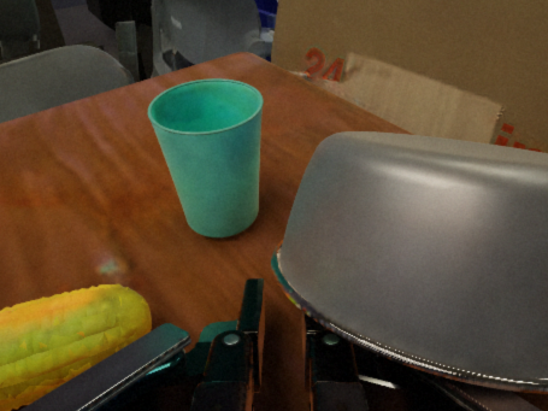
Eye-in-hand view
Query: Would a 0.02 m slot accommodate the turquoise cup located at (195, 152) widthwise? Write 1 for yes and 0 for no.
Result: 0
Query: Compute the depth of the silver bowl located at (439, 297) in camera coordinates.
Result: about 0.098 m
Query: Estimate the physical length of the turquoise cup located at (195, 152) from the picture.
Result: about 0.077 m
